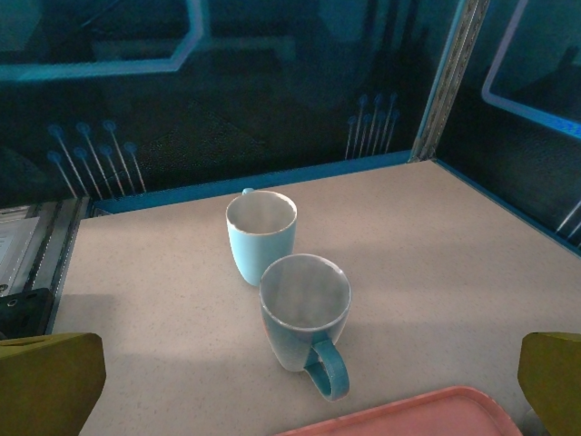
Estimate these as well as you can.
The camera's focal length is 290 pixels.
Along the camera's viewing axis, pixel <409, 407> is 276 mm out.
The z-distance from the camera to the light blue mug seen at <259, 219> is 393 mm.
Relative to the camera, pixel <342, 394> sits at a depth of 219 mm.
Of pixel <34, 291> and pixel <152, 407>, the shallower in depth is pixel <152, 407>.
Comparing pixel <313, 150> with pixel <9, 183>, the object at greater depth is pixel <313, 150>.
